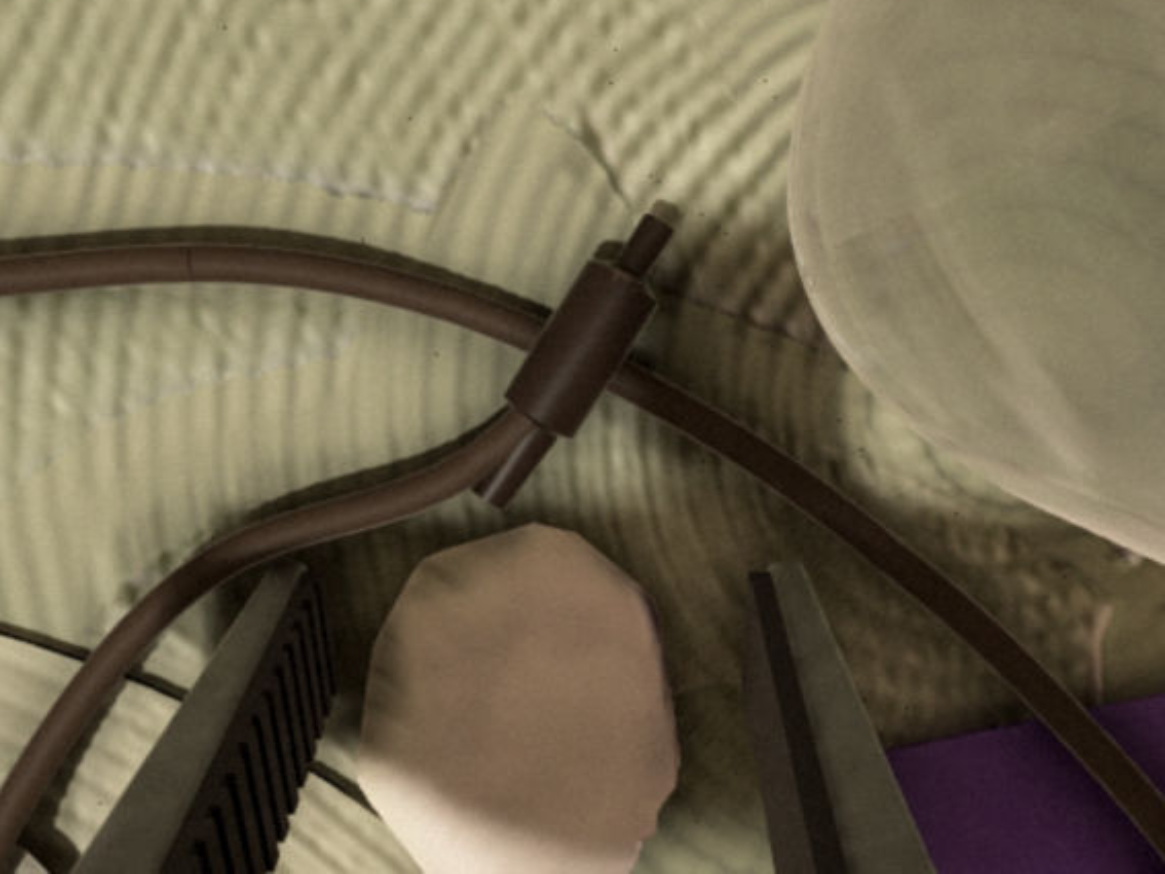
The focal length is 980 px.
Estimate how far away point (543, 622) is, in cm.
14.1
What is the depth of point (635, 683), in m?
0.141
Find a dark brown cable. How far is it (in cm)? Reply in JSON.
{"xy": [576, 330], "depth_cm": 13.3}
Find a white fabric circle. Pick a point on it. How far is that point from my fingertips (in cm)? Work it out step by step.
Where the fingertips would meet: at (541, 602), depth ≈ 14.6 cm
White fabric circle: at (557, 696), depth ≈ 14.1 cm
Forward = object depth - fingertip depth = 14.1 - 14.6 = -0.5 cm
Right of the fingertips ≈ 0.3 cm
Down from the fingertips ≈ 1.2 cm
Total distance = √(forward² + right² + down²) = √((-0.5)² + 0.3² + 1.2²) = 1.3 cm
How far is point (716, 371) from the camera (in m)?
0.147
